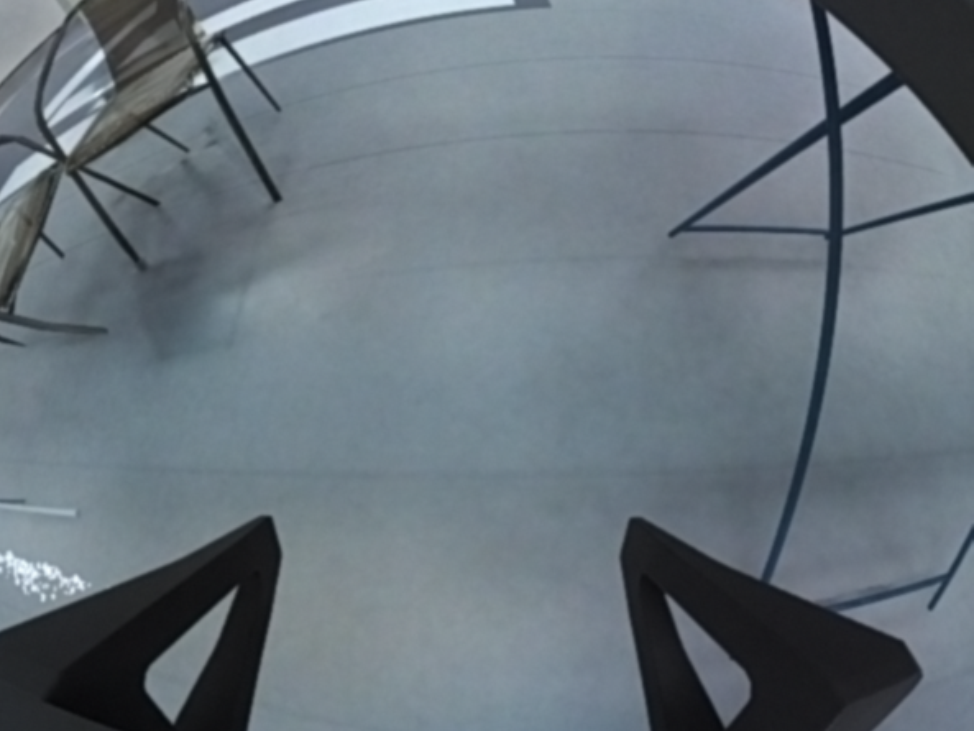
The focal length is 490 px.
left/right + up/down from the gripper axis to the spot at pixel (x=836, y=165) -> right by 31.1 cm, up by 14.0 cm
left/right + up/down from the gripper axis to the spot at pixel (x=828, y=96) -> right by 30.0 cm, up by 19.8 cm
Along the approach vector, what's the offset from the TCP to the spot at pixel (x=828, y=96)? -> about 24.9 cm
Looking at this photo, what's the depth of the spot at pixel (x=836, y=165)? -> about 26.8 cm
